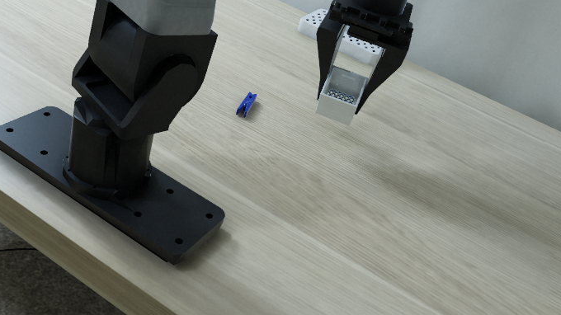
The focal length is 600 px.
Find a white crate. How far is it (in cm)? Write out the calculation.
Position in the image: (353, 82)
Opposite edges: (331, 119), (350, 70)
Span in the image = √((350 − 331)² + (119 − 70)²) = 53 px
Physical span ≈ 5.4 cm
Distance from the camera = focal length × physical span / span in the image = 600 × 5.4 / 53 = 61.1 cm
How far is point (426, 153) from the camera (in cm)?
67.8
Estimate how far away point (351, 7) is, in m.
0.580
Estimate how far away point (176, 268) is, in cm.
44.2
